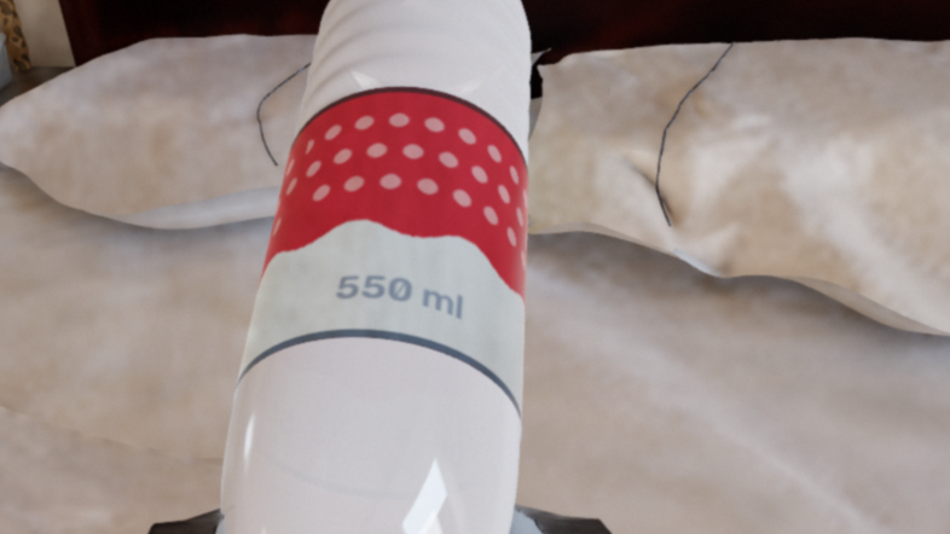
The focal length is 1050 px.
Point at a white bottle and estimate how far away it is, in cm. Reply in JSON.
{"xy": [359, 299], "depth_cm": 21.2}
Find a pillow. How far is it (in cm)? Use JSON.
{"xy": [92, 133], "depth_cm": 157.8}
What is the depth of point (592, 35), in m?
1.548
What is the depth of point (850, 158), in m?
1.081
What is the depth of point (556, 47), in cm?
158.6
